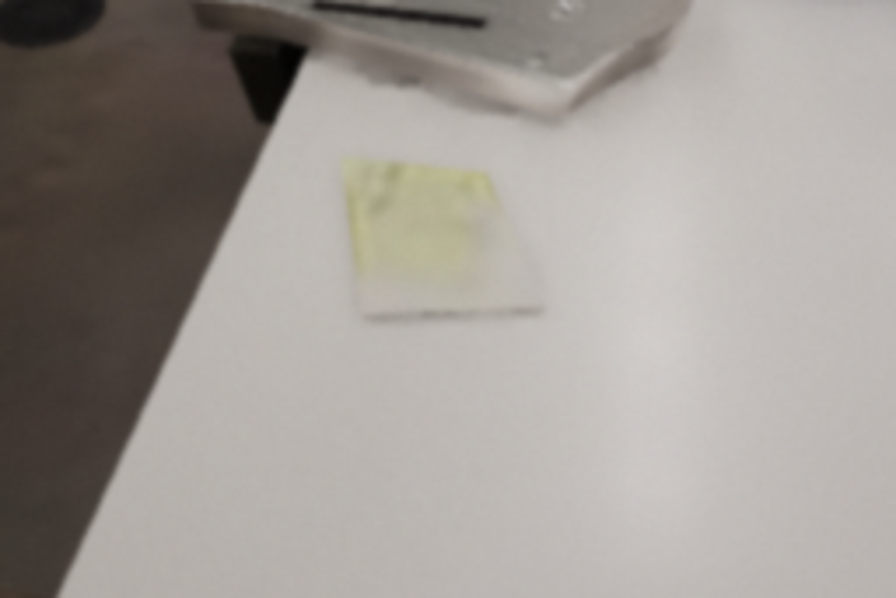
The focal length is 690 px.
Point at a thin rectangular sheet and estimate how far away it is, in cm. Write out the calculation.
Pixel: (446, 229)
Opposite edges: (350, 237), (513, 230)
Apparent span = sqrt((513 - 350)^2 + (237 - 230)^2) = 163 px
True span ≈ 7.3 cm
Distance = focal length * true span / apparent span = 690 * 7.3 / 163 = 30.9 cm
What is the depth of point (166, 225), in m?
1.107
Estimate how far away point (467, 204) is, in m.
0.320
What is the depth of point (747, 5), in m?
0.422
